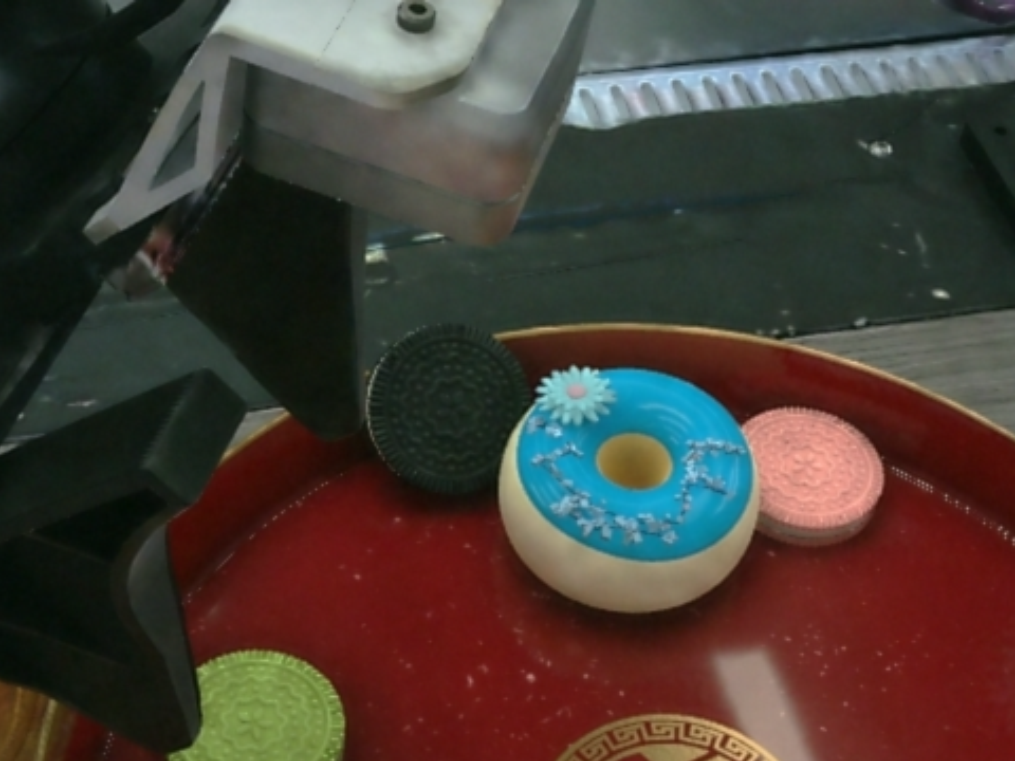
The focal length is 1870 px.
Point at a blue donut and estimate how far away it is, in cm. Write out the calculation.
Location: (603, 425)
Edges: (503, 459), (754, 522)
Span in the image = √((754 - 503)² + (522 - 459)²) = 259 px
Actual span ≈ 6.7 cm
Depth = focal length · actual span / span in the image = 1870 · 6.7 / 259 = 48.4 cm
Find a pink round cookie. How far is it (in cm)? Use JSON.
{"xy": [789, 444], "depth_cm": 52.3}
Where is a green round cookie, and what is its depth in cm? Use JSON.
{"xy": [282, 704], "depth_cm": 45.5}
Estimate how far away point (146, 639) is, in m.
0.329
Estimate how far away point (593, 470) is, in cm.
48.3
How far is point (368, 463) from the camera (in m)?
0.518
